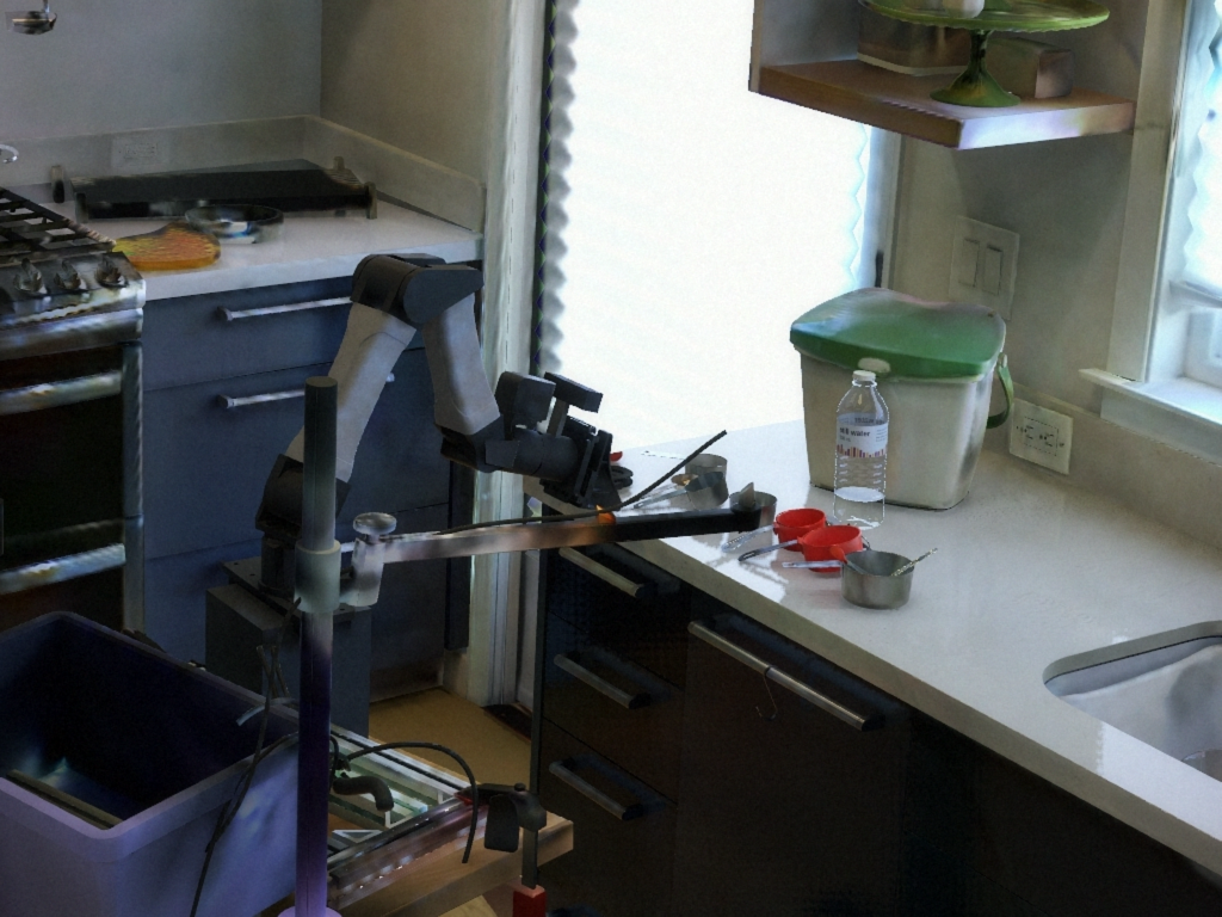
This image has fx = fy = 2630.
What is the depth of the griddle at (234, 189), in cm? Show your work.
True span ~ 55.1 cm
Opposite edges: (70, 192), (375, 187)
Span in the image = sqrt((375 - 70)**2 + (192 - 187)**2) = 305 px
Distance = focal length * true span / span in the image = 2630 * 55.1 / 305 = 475.1 cm
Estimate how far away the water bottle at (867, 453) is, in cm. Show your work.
True span ~ 6.4 cm
Opposite edges: (835, 452), (886, 455)
Span in the image = sqrt((886 - 835)**2 + (455 - 452)**2) = 51 px
Distance = focal length * true span / span in the image = 2630 * 6.4 / 51 = 330.0 cm
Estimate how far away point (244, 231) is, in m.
4.59
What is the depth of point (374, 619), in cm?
483.5
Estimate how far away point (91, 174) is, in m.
4.92
